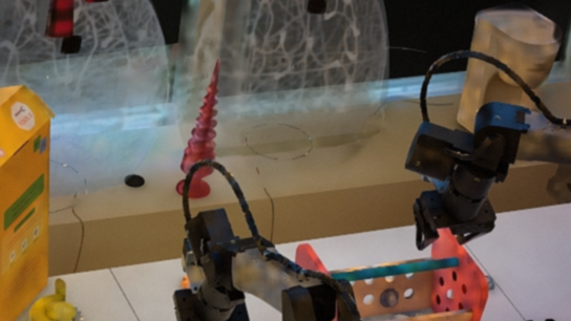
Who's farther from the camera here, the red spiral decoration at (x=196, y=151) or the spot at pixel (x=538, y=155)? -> The red spiral decoration at (x=196, y=151).
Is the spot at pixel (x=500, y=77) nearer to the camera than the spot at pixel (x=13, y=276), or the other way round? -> The spot at pixel (x=13, y=276).
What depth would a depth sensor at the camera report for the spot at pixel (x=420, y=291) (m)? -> ~3.58m.
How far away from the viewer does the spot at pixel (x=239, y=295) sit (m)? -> ~3.17m.
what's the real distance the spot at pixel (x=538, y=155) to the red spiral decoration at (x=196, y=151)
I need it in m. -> ~1.35m.
